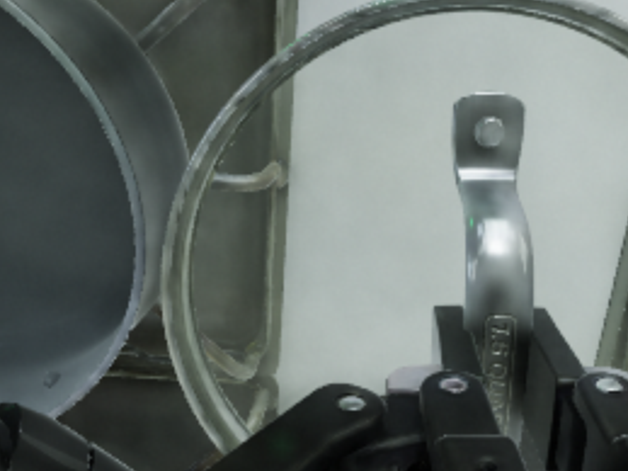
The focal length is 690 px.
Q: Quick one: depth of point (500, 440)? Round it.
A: Somewhere near 0.10 metres.
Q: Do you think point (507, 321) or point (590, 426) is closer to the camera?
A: That would be point (590, 426).
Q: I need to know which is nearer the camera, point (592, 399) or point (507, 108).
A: Closer: point (592, 399)
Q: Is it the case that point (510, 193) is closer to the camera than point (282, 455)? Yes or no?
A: No.
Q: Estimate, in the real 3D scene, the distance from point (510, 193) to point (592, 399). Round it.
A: My estimate is 0.06 metres.
